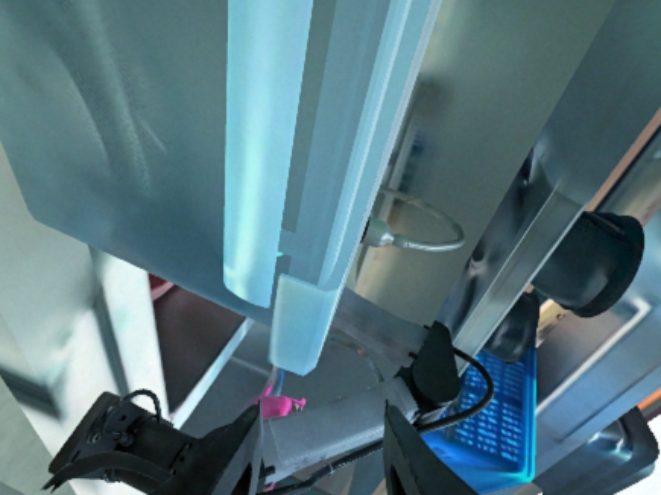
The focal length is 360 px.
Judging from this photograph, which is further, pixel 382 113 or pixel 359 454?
pixel 359 454

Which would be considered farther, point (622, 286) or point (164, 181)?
point (622, 286)

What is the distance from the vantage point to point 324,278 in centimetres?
13.7

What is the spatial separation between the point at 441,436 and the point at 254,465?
2.533ft

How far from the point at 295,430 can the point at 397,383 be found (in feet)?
0.465

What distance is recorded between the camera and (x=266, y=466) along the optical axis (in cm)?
36.8

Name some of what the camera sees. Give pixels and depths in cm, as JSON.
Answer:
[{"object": "tap", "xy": [377, 231], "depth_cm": 52.6}, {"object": "black pan", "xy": [604, 298], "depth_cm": 58.2}]

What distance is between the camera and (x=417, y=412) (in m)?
0.441

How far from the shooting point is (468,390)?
78.9cm

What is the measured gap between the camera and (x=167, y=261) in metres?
0.181

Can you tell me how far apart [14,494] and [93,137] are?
1.727 metres

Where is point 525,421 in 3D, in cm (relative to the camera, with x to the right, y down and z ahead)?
(40.0, 35.8, 74.3)

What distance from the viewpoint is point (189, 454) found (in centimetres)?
35.3

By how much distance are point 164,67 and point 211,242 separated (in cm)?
7.0

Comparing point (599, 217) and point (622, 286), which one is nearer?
point (622, 286)

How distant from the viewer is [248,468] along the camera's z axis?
4.54 inches

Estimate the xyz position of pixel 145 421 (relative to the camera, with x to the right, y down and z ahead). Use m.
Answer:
(-0.196, 0.184, 0.380)

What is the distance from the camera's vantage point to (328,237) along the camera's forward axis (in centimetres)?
12.8
